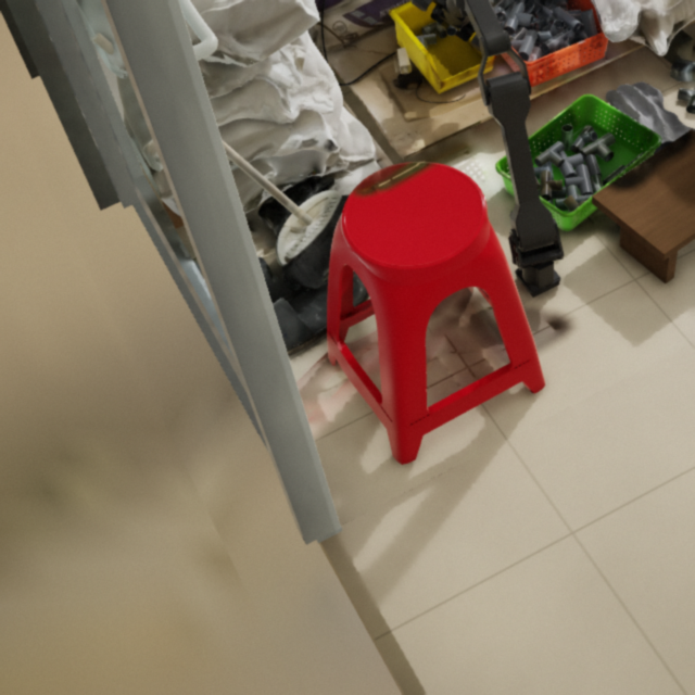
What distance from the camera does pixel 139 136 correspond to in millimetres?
2287

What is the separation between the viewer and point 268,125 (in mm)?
2334

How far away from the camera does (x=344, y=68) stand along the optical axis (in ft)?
8.663

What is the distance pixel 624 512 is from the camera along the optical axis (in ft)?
6.624

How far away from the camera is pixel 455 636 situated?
1.934 metres

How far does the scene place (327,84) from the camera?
2353 millimetres

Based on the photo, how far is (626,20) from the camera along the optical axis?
244.1 cm

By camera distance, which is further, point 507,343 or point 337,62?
point 337,62

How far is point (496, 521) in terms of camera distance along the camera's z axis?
204.0 cm

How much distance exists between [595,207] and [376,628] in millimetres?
952

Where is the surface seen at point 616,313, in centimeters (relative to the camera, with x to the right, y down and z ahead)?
(49.9, -6.3, 225.1)

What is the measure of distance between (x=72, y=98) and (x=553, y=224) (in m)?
0.952

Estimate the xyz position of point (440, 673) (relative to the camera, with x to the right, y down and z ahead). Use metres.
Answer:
(0.146, 0.512, 1.903)

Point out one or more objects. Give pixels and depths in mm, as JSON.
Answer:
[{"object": "red plastic stool", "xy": [442, 211], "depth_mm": 1881}, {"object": "low wooden seat", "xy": [658, 231], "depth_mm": 2198}]

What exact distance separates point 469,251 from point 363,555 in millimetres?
557

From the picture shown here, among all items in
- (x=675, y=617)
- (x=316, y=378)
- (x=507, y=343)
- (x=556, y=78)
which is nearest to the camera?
(x=675, y=617)

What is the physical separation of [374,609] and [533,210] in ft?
2.521

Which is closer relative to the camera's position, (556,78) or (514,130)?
(514,130)
